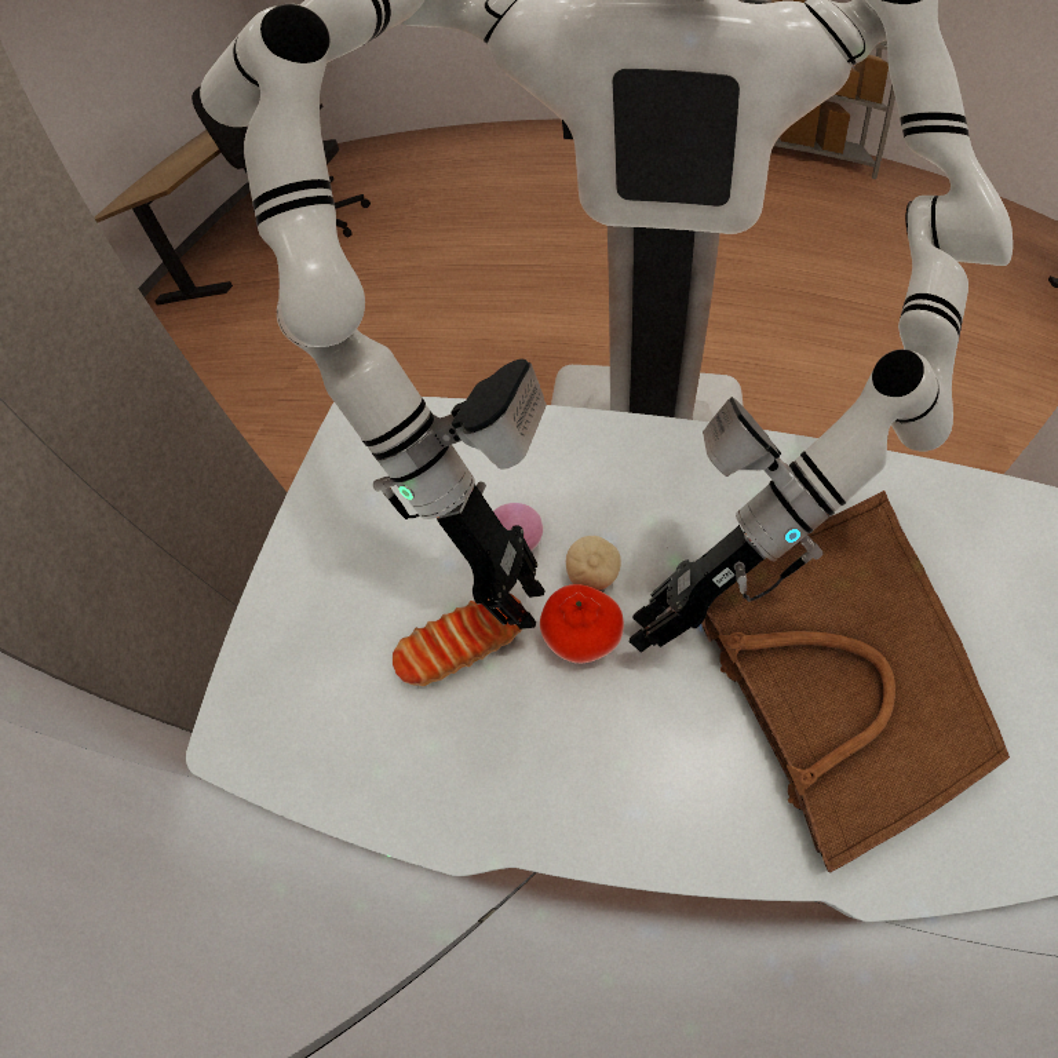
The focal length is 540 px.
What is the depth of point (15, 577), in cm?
60.2
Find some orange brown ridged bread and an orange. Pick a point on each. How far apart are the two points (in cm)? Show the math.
Orange brown ridged bread: pixel (424, 652), depth ≈ 54.9 cm
Orange: pixel (586, 621), depth ≈ 50.3 cm
Gap across the image ≈ 16.7 cm
Depth gap = 54.9 − 50.3 = 4.6 cm
Straight-line distance = √(gap across the image² + depth gap²) = √(16.7² + 4.6²) = 17.3 cm
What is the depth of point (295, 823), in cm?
50.6
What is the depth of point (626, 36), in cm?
34.0
